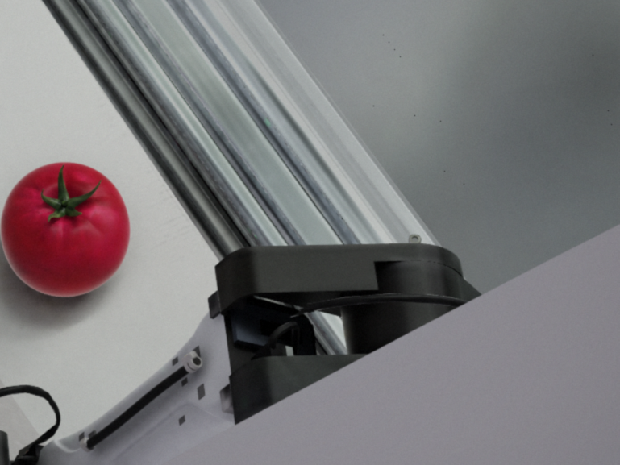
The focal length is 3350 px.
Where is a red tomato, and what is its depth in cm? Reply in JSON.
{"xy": [67, 210], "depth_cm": 202.3}
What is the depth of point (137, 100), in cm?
216.4
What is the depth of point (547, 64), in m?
2.15
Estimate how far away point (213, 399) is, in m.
1.61
